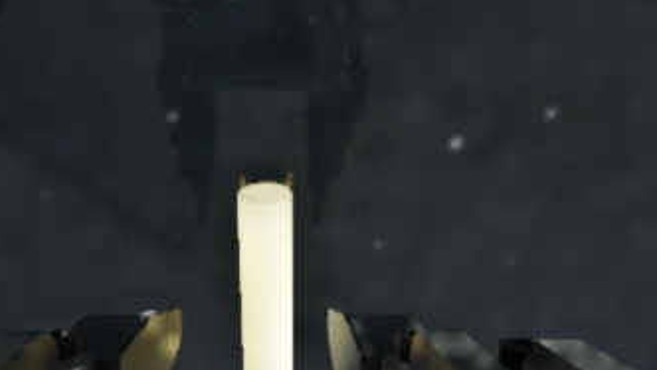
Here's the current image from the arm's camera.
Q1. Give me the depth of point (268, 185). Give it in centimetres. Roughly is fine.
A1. I'd say 17 centimeters.

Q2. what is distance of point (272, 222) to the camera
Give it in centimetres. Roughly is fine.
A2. Depth: 16 centimeters.

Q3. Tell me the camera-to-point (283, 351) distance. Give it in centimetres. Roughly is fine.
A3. Around 18 centimeters.

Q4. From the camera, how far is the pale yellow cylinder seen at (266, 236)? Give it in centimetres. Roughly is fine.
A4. Close to 16 centimeters.

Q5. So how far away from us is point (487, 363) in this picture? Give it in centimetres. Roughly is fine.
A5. Looks like 7 centimeters.

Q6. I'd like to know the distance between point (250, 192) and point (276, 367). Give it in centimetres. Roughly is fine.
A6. ~5 centimeters

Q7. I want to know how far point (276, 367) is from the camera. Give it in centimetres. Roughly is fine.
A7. Depth: 18 centimeters.

